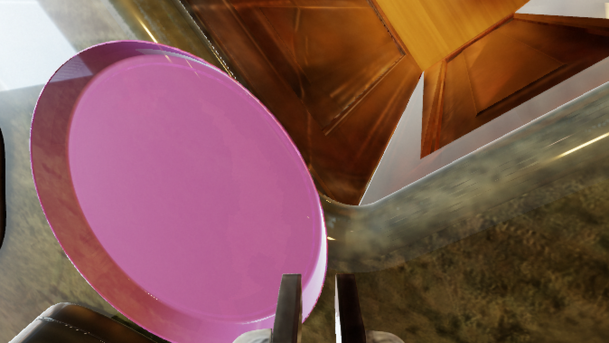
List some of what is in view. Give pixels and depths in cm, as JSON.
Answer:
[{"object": "purple plate", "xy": [140, 142], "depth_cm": 21.8}]

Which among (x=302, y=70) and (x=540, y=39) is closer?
(x=302, y=70)

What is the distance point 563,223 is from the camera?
157 millimetres

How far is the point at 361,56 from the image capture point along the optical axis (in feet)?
1.743

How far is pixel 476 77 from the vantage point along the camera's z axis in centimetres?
43.6

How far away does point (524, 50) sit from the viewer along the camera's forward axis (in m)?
0.399

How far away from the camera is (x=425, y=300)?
19.4 centimetres

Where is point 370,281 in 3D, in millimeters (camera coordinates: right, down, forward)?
(35, 58, 202)

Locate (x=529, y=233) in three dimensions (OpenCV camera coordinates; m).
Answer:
(0.098, 0.027, 0.163)

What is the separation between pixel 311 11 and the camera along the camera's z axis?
44.9 centimetres

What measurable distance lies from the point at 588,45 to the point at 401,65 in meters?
0.441

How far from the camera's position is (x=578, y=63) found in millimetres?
263

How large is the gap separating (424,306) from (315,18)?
35.9cm

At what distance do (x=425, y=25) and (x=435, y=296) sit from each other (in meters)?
0.923

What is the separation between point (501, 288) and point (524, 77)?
0.678 feet

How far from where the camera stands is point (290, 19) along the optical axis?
0.381 m

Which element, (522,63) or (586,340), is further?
(522,63)

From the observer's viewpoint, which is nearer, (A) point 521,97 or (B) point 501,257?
(B) point 501,257
